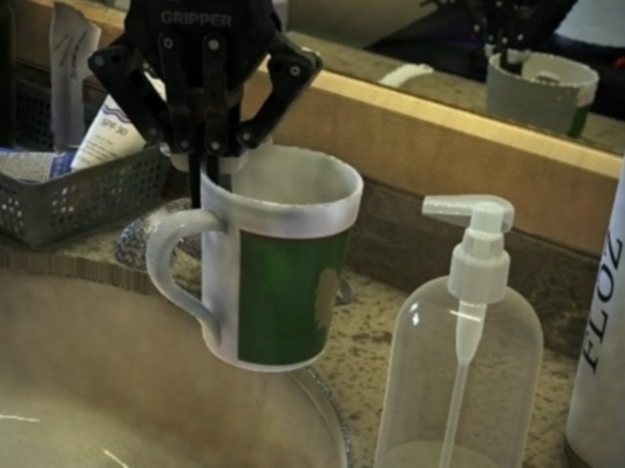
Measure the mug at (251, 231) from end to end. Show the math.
Physical size ≈ 13.1 cm
Edges: (221, 358), (272, 144)
Size in the image = √((272 − 221)² + (358 − 144)²) = 220 px
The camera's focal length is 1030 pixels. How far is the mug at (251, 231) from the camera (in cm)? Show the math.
Depth = focal length × physical size ÷ size in the image = 1030 × 13.1 ÷ 220 = 61.3 cm
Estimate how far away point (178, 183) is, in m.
0.859
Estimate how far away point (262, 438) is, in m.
0.721
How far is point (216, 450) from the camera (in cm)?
76.2
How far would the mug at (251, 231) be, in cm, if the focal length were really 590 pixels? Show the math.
Depth = focal length × physical size ÷ size in the image = 590 × 13.1 ÷ 220 = 35.1 cm
